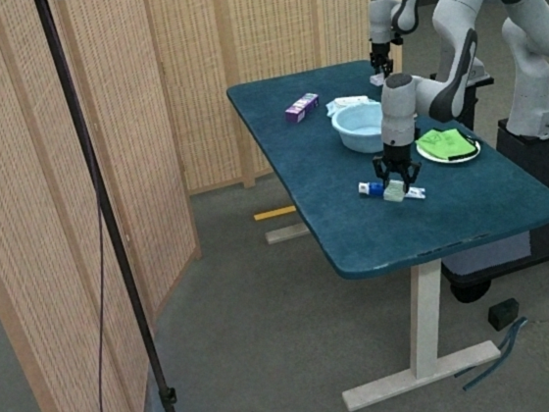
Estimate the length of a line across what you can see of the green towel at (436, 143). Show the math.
Actual size ~ 19.4 cm
Edge pixels: (415, 143), (475, 145)
Size in pixels = sqrt((475 - 415)**2 + (145 - 143)**2) = 60 px
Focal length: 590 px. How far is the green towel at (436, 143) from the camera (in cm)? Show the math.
Distance from the camera = focal length * actual size / size in pixels = 590 * 19.4 / 60 = 190.8 cm
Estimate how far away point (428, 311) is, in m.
1.90
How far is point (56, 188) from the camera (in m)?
1.44
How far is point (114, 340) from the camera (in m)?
1.77
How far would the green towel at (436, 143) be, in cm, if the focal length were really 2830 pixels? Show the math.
Distance from the camera = focal length * actual size / size in pixels = 2830 * 19.4 / 60 = 915.0 cm
